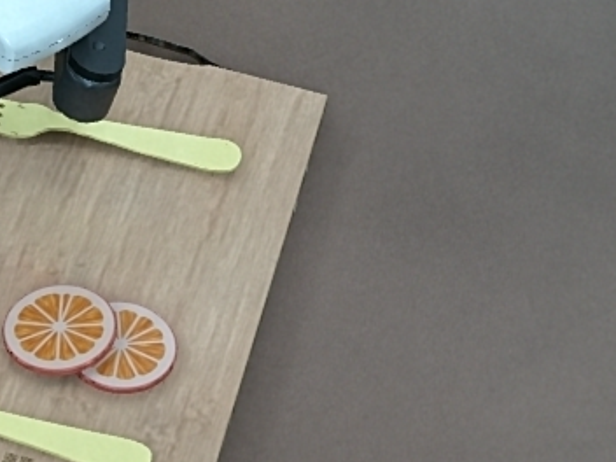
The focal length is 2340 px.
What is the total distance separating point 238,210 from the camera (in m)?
1.28

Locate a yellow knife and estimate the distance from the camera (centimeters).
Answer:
(109, 454), 115.3 centimeters

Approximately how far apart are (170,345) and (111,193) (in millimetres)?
112

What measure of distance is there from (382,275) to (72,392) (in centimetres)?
20.0

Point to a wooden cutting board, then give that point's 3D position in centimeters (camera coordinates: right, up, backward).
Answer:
(77,224), at (-12.3, 0.3, -125.5)

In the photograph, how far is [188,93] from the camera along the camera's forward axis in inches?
52.47

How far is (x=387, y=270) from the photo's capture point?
1289 millimetres

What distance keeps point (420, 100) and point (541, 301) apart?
0.16m

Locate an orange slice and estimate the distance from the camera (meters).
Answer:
(144, 345), 1.200 meters

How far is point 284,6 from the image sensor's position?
1420 millimetres

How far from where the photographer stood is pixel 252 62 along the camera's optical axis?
1383 mm

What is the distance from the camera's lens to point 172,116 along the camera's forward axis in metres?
1.32

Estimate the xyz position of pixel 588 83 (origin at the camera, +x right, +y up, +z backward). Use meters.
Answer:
(0.169, 0.089, -1.413)

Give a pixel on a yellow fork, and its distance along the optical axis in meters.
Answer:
(193, 147), 1.299 meters

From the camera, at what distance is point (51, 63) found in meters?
1.33

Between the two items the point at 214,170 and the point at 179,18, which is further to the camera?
the point at 179,18

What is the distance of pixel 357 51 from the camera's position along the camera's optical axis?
140.2 cm

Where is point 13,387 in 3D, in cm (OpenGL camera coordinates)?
(-14.8, -7.9, -117.6)

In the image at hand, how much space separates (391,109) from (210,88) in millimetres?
110
